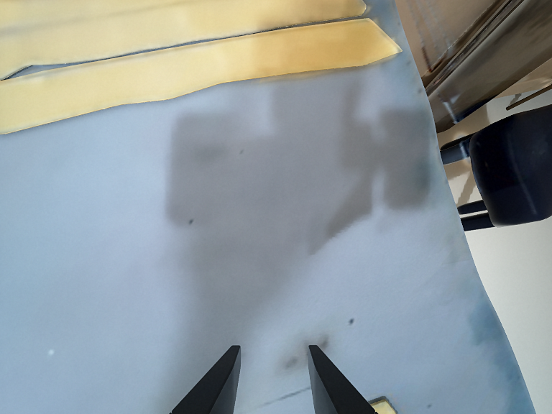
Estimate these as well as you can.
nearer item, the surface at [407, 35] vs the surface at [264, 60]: the surface at [264, 60]
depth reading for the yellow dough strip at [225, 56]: 13.8 cm
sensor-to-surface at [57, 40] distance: 12.8 cm
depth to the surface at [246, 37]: 14.1 cm
